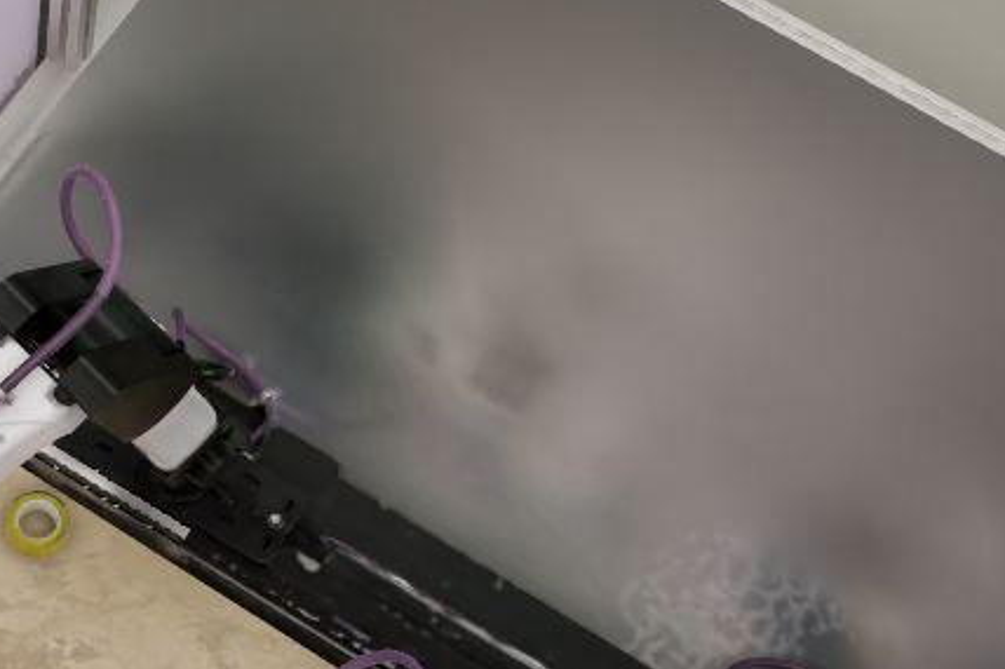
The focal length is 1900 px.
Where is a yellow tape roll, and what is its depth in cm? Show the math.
Location: (27, 545)
Opposite edges: (37, 490), (37, 558)
Span in pixels = 558 - 490 = 68 px
True span ≈ 5.1 cm
Distance from the camera = focal length · true span / span in pixels = 1900 · 5.1 / 68 = 142.5 cm
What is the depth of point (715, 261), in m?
1.629
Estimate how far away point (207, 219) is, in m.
1.576
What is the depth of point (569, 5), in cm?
173.6
